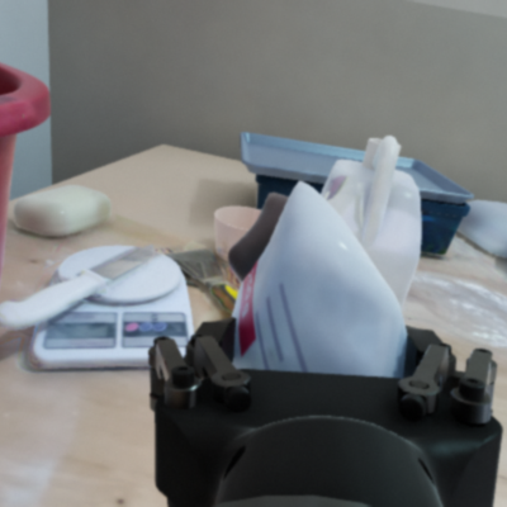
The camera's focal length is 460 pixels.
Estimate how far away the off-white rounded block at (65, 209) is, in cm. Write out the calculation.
Real size ≈ 14.6 cm
Edge pixels: (15, 223), (108, 198)
Size in pixels = √((108 − 15)² + (223 − 198)²) = 96 px
Depth = focal length × real size / size in pixels = 460 × 14.6 / 96 = 70.0 cm
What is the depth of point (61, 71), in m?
1.387
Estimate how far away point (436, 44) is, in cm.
116.5
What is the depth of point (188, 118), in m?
1.363
